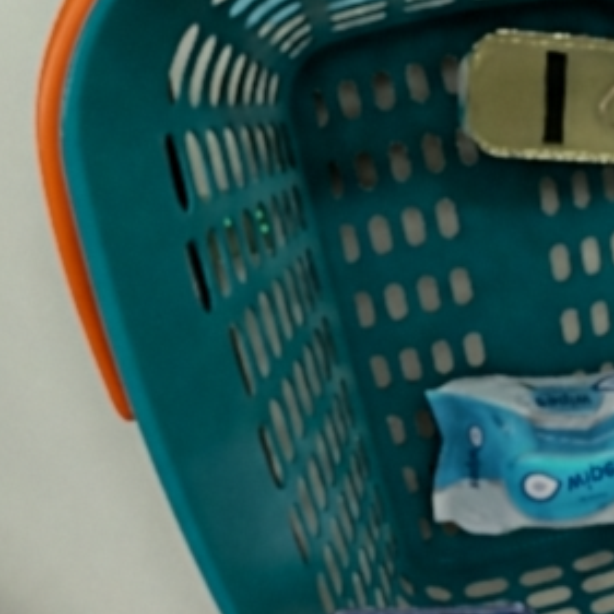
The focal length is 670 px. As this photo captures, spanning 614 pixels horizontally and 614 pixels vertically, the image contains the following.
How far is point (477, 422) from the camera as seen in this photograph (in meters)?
0.33

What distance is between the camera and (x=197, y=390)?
0.17 metres

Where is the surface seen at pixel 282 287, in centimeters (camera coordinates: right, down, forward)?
(-1.0, -0.8, 26.9)

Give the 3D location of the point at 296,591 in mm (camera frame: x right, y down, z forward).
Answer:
(-6, 94, 208)

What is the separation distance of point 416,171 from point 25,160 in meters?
0.20

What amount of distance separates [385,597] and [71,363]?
7.98 inches

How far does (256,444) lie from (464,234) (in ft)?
0.60

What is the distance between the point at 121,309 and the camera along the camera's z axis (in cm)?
14.4

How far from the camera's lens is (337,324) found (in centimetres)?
34.1

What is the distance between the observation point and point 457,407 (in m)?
0.33

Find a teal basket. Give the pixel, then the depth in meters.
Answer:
(84, 154), 0.140 meters

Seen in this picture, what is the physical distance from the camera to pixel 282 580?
0.654 ft

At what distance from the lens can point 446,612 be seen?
0.12 m

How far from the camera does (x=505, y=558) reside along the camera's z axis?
384 millimetres

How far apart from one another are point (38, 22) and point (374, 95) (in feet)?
0.59
